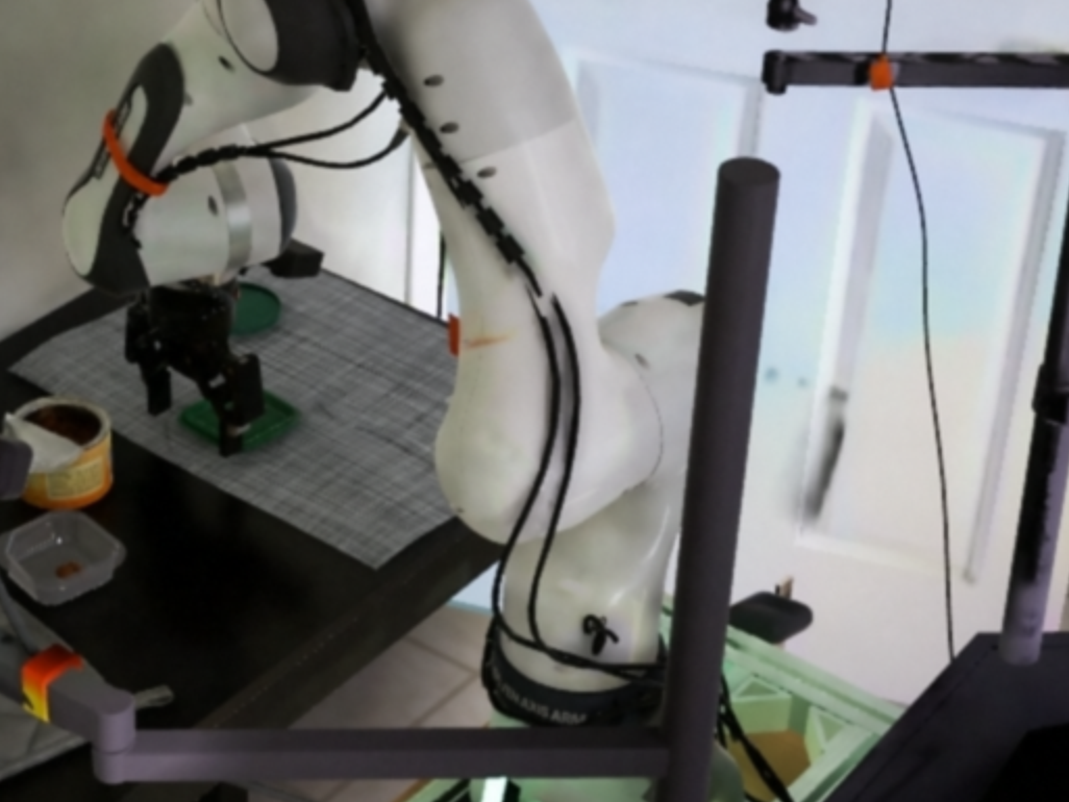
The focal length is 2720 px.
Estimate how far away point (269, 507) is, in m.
2.31
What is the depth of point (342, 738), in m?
1.41
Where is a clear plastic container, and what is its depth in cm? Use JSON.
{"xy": [30, 553], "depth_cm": 224.3}
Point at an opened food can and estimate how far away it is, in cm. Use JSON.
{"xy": [53, 480], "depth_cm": 228.2}
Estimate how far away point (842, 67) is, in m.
2.10
